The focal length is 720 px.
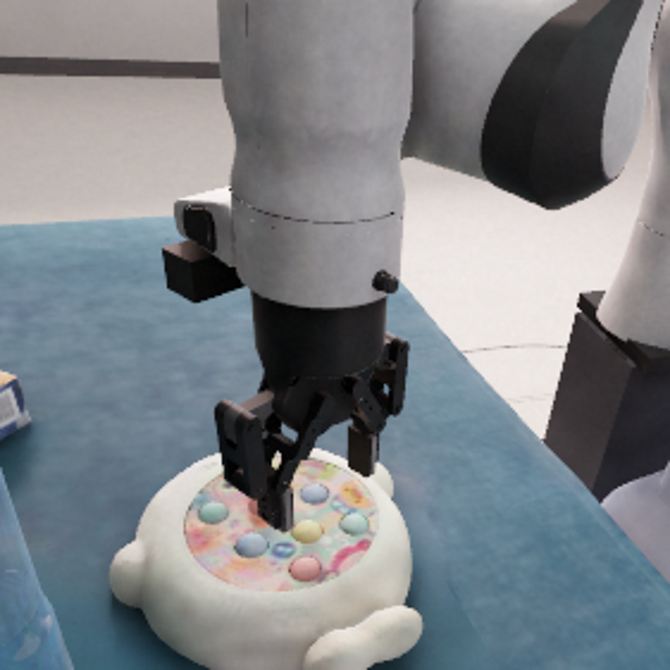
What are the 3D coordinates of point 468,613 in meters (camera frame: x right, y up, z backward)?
(0.105, -0.220, -0.531)

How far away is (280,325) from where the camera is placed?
0.401m

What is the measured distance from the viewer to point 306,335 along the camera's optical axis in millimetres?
397

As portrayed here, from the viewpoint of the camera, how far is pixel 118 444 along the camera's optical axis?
704mm

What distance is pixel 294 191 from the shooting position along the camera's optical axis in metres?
0.356

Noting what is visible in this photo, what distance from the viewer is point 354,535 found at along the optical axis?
0.540 meters

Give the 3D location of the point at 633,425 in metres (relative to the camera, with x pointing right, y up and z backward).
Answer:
(0.404, -0.123, -0.901)

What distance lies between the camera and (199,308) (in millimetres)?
917

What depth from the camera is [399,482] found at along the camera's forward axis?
66.0 centimetres

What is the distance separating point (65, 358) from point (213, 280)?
1.420 feet

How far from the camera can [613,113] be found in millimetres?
338

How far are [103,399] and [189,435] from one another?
0.100 m

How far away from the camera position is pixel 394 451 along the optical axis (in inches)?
27.46

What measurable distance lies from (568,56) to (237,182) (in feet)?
0.547

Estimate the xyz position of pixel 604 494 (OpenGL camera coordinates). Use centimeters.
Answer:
(39.2, -23.3, -96.6)
